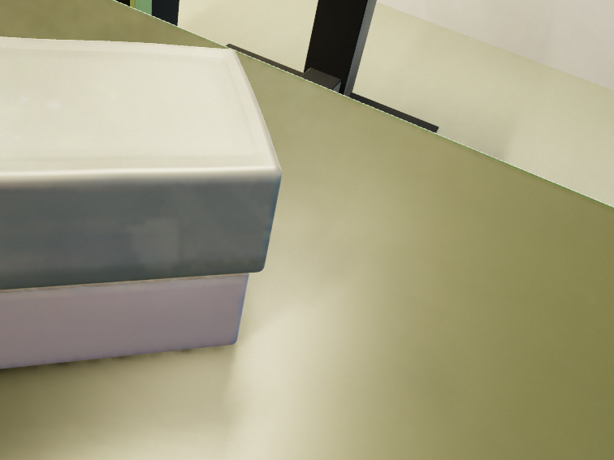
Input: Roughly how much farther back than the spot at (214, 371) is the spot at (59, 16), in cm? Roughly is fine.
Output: 11
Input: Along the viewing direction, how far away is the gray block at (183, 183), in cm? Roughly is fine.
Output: 12
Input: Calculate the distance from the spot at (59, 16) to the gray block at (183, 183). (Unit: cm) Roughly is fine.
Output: 19
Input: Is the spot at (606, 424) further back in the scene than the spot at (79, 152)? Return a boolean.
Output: true
